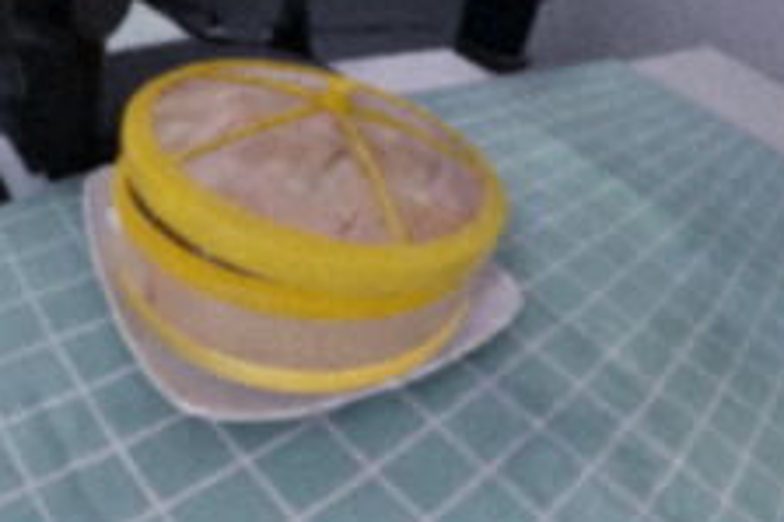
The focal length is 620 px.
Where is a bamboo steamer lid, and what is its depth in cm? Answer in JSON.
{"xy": [334, 211], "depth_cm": 27.3}
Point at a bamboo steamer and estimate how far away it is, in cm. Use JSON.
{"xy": [246, 331], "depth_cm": 27.8}
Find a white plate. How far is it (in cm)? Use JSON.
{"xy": [187, 387], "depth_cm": 28.4}
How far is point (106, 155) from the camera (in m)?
0.445
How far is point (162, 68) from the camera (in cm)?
56.4
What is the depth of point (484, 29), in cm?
79.1
